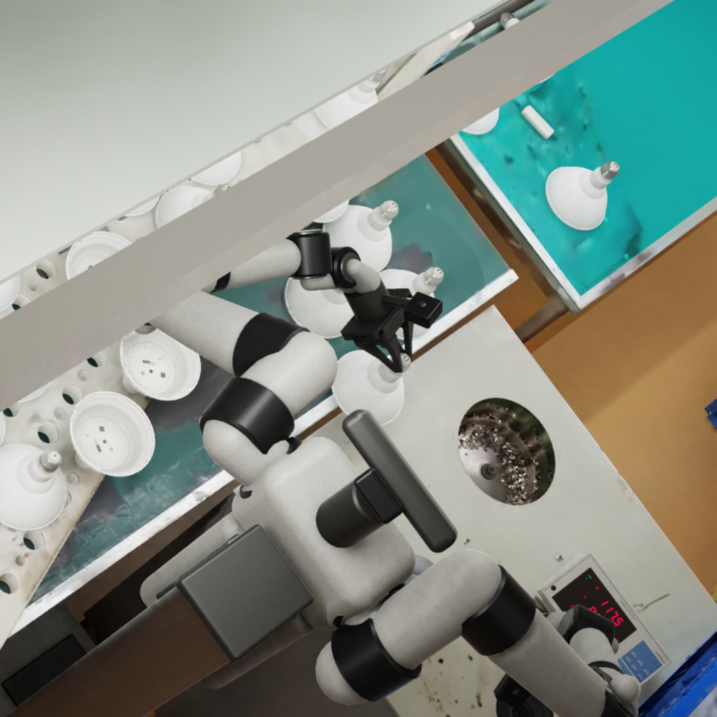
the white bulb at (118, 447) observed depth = 2.60m.
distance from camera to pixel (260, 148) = 2.98m.
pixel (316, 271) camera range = 2.64m.
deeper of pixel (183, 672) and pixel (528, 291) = Pixel (528, 291).
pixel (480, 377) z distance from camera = 3.14m.
